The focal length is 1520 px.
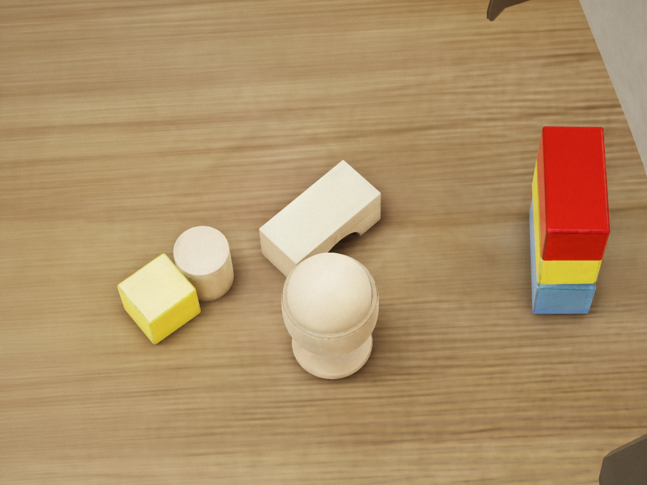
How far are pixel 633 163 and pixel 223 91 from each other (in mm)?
235

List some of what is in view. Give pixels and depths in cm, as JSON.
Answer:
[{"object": "red block", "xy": [584, 162], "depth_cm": 74.3}, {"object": "yellow cube", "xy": [163, 283], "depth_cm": 78.8}, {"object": "wooden cup", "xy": [340, 352], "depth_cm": 75.4}, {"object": "wooden egg", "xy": [328, 287], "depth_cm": 72.8}, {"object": "cream wooden block", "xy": [311, 228], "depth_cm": 79.9}]

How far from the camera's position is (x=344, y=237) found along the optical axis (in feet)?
2.718

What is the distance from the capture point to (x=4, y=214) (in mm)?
841

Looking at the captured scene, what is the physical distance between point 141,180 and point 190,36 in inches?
3.98

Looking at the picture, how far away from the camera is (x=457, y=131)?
2.819 ft

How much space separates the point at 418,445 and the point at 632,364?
120mm

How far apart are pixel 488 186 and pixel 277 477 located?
20.3 centimetres

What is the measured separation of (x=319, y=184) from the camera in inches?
31.96

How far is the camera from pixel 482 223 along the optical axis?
831 millimetres

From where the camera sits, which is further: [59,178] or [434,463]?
[59,178]

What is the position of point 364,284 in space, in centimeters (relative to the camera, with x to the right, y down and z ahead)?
(2.0, 2.0, 73.8)

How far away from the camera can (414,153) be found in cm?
85.3

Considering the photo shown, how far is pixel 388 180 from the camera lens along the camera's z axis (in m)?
0.845

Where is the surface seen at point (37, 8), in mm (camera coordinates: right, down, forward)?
(-170, -139, 908)

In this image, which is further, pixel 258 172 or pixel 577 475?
pixel 258 172

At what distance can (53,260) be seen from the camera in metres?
0.826

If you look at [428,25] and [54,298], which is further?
[428,25]
